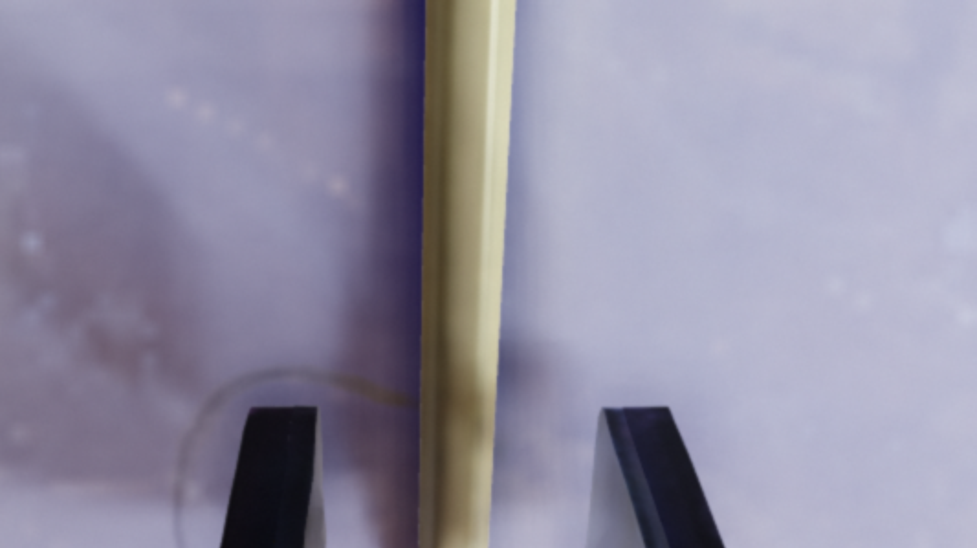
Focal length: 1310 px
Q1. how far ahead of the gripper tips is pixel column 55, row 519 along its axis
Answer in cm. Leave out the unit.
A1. 0.8

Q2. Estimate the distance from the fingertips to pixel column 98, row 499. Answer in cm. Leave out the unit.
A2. 4.1

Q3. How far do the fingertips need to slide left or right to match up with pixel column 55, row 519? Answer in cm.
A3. left 4.4

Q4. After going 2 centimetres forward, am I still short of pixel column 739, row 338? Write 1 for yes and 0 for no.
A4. 0

